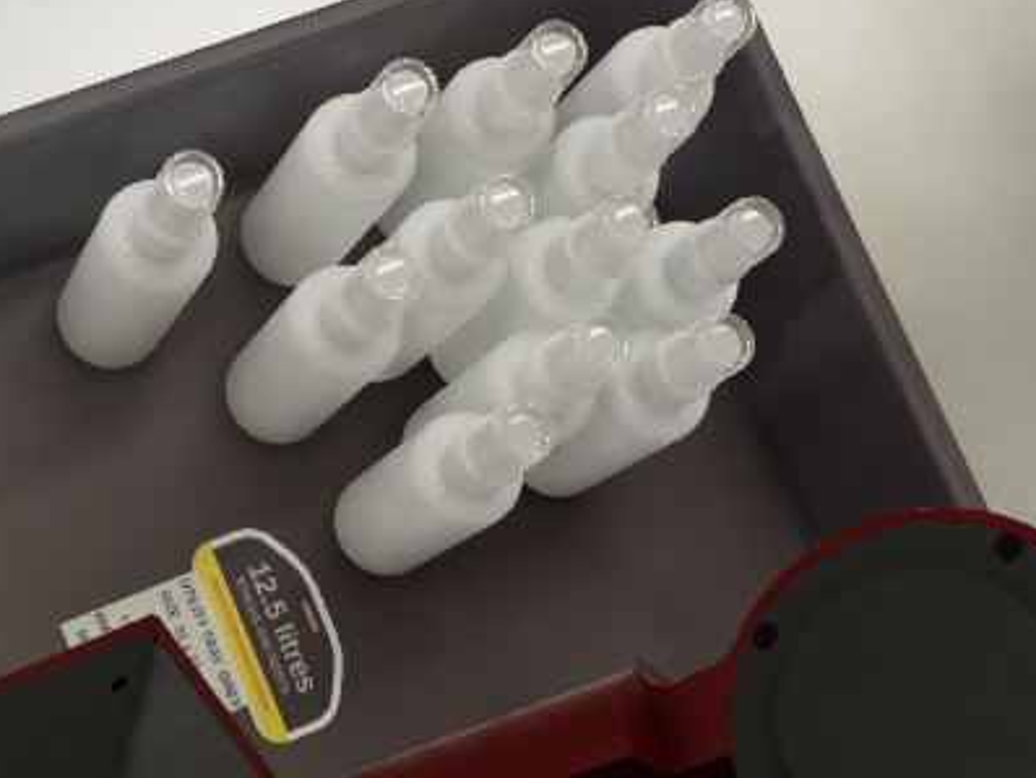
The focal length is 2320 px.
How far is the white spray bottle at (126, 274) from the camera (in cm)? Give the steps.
Real size ≈ 3.9 cm
Endpoints: (83, 247), (180, 309)
Apparent size = sqrt((180 - 83)^2 + (309 - 247)^2) = 115 px
Distance = focal length * real size / apparent size = 2320 * 3.9 / 115 = 78.7 cm
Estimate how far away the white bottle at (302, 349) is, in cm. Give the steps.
Real size ≈ 3.8 cm
Endpoints: (270, 317), (351, 398)
Apparent size = sqrt((351 - 270)^2 + (398 - 317)^2) = 115 px
Distance = focal length * real size / apparent size = 2320 * 3.8 / 115 = 76.7 cm
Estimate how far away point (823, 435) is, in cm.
85.8
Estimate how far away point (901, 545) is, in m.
0.315
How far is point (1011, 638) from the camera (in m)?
0.301
